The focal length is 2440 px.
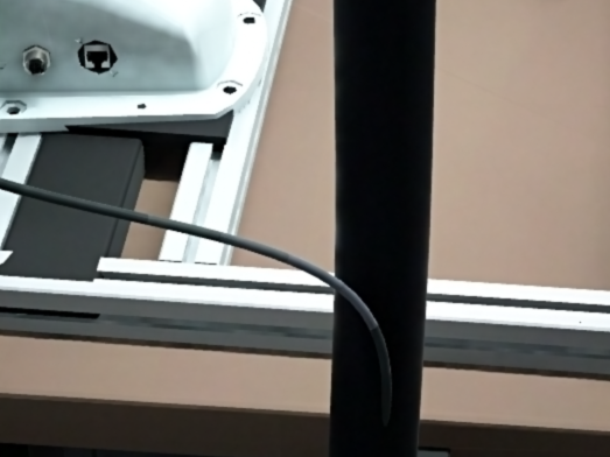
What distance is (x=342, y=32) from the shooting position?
1036 millimetres

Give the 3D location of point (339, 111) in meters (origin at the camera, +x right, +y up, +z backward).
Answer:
(0.015, 0.051, -1.064)

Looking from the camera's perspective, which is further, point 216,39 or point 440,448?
point 216,39

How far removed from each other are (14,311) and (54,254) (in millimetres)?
39

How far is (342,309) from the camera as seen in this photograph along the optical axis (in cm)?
113.1

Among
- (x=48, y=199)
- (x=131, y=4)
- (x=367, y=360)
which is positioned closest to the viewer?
(x=48, y=199)

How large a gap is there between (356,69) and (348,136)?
0.038 metres

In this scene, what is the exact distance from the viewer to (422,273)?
111.9 cm

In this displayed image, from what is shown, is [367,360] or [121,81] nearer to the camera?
[367,360]

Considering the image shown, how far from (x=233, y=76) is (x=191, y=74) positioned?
35 mm

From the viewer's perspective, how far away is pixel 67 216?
4.632 ft

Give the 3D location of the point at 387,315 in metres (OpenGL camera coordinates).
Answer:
(0.038, -0.040, -1.121)

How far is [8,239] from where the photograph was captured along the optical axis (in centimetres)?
139.5

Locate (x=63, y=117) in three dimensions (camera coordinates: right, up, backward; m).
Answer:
(-0.146, 0.067, -1.473)

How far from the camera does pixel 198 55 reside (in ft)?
4.851

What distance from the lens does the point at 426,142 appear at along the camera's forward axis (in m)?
1.072

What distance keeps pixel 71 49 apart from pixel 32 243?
0.142m

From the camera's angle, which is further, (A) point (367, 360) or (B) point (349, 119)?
(A) point (367, 360)

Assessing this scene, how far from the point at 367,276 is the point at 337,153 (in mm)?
62

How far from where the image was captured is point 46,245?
139.0cm

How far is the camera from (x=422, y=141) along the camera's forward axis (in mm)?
1069

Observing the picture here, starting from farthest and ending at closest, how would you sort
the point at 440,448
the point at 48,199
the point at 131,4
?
the point at 131,4
the point at 440,448
the point at 48,199

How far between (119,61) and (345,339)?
1.292 feet
